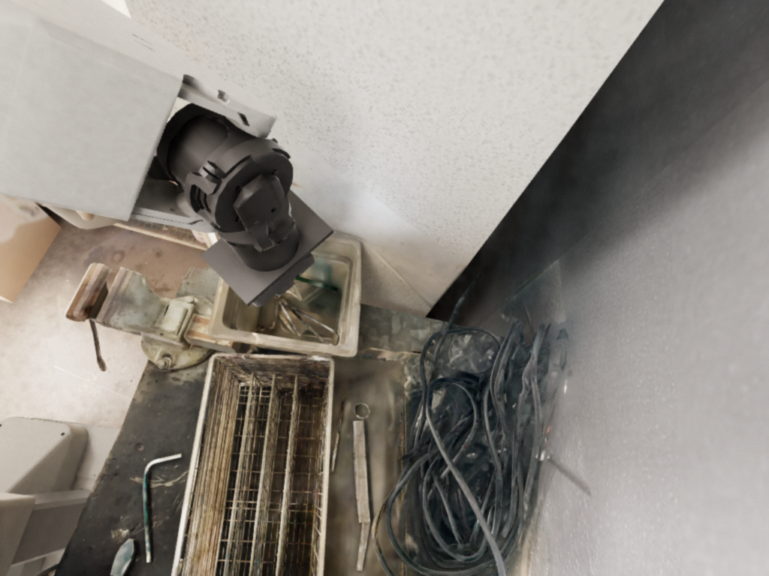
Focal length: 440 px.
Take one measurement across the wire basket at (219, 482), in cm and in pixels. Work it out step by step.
Physical size: about 15.6 cm
Edge pixels: (190, 462), (328, 469)
Size in pixels = sqrt((328 - 190)^2 + (469 - 462)^2) = 138 px
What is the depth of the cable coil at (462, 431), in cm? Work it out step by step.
Physical size: about 18.9 cm
Edge pixels: (414, 419), (538, 451)
Size in pixels = sqrt((538 - 414)^2 + (451 - 419)^2) = 128 px
Distance = focal length * physical size / size in pixels = 440 * 18.9 / 128 = 65.0 cm
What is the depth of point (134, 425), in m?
0.65
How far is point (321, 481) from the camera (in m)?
0.59
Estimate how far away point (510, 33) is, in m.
0.31
